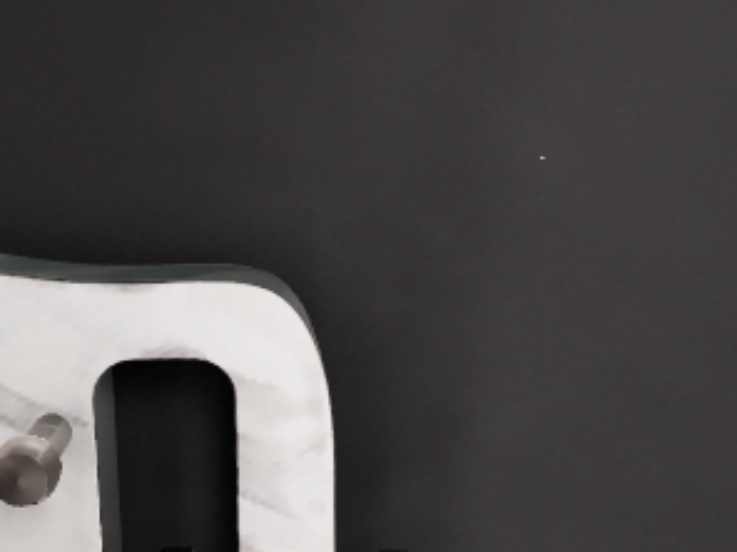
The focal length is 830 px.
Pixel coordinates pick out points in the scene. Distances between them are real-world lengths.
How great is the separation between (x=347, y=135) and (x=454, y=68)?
0.084 feet

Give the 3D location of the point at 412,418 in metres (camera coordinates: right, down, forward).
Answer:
(0.010, 0.033, 0.189)

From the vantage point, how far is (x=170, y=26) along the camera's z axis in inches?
6.62

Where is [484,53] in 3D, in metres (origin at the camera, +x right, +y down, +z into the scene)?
(0.023, -0.045, 0.177)

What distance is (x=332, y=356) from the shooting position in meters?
0.184

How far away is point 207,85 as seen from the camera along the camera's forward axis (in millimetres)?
171

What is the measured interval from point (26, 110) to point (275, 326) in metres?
0.069

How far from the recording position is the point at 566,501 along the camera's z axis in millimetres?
197

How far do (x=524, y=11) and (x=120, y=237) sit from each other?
0.095 metres

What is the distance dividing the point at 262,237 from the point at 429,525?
0.257ft

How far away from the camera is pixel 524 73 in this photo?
0.587ft

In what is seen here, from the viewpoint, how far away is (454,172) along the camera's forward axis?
7.11 inches

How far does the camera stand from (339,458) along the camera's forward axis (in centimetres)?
18.8

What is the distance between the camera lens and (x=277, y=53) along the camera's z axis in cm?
17.2

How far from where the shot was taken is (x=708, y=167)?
0.615ft

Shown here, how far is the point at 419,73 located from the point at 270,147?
1.35 inches

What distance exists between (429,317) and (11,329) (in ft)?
0.290

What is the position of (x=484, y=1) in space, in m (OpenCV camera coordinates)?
(0.023, -0.055, 0.176)
